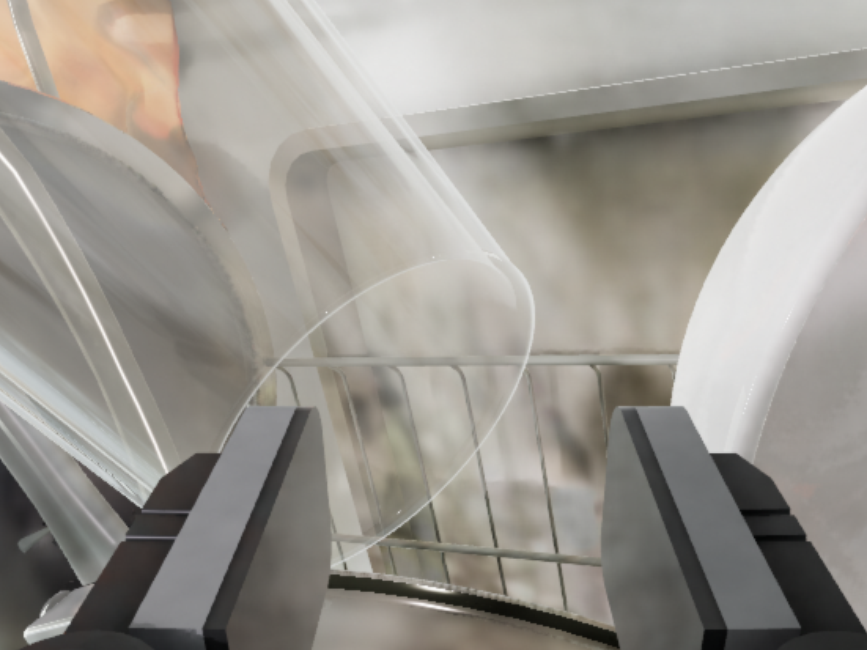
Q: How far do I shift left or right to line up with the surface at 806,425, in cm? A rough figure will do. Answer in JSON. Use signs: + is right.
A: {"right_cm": 8}
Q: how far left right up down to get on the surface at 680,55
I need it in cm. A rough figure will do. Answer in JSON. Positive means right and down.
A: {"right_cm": 6, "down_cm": -2}
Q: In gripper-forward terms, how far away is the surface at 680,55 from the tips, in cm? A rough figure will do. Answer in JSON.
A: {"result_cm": 21}
